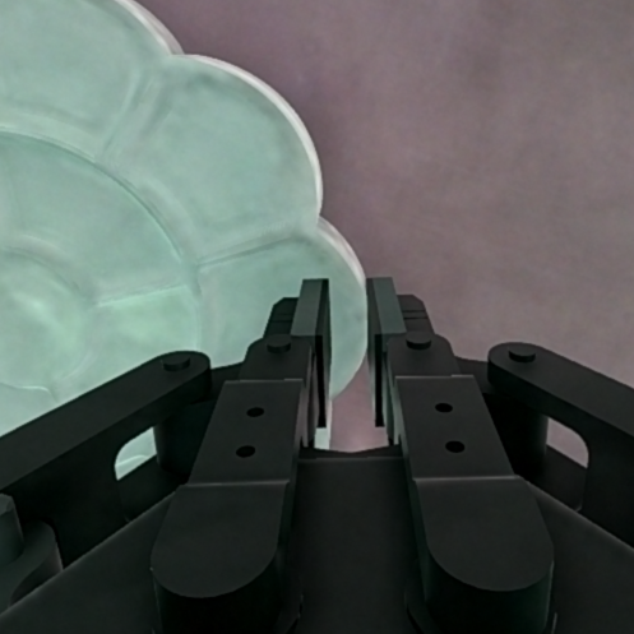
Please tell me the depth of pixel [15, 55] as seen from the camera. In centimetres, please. 13.9 centimetres
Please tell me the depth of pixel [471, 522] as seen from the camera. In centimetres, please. 6.1 centimetres
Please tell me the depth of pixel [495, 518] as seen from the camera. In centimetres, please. 6.1 centimetres
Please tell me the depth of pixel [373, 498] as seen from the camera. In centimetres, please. 7.8 centimetres
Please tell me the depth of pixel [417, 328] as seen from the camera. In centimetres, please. 13.3 centimetres
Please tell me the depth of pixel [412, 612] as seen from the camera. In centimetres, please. 6.1 centimetres
